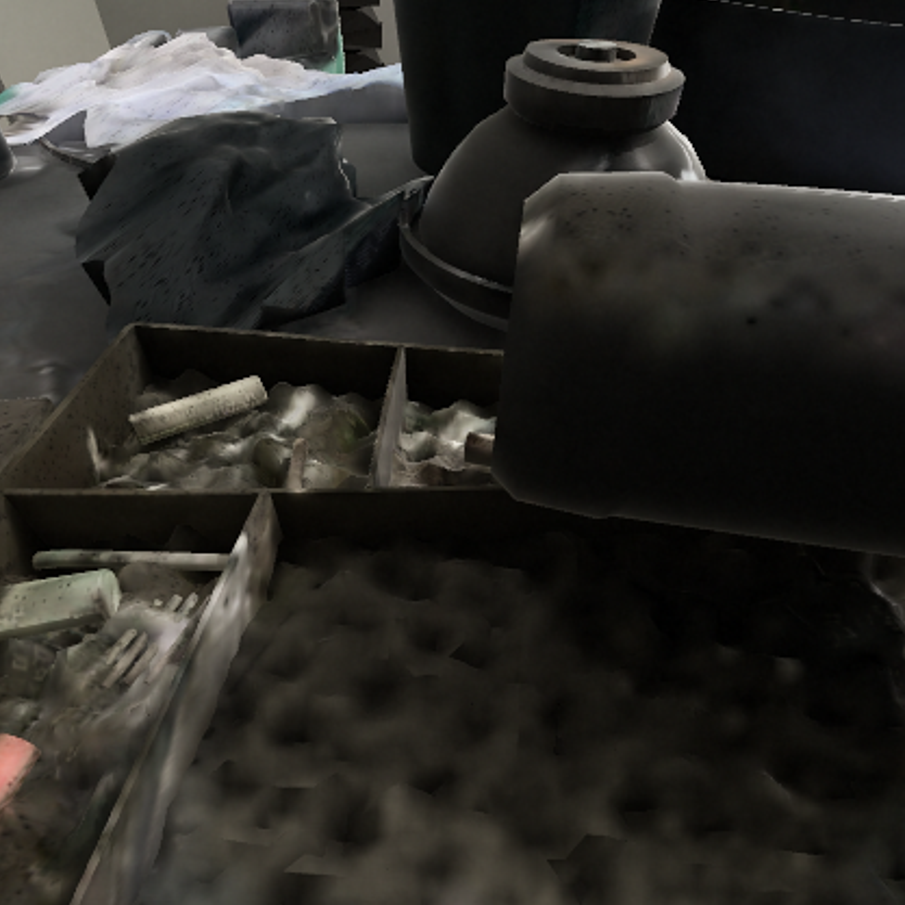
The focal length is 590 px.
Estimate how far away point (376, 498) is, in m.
0.157
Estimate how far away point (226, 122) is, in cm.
28.6
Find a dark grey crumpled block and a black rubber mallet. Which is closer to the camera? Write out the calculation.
Dark grey crumpled block: pixel (241, 257), depth ≈ 27.4 cm
Black rubber mallet: pixel (888, 417), depth ≈ 9.0 cm
Depths: 9.0 < 27.4
Closer to the camera: black rubber mallet
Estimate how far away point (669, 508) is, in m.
0.113
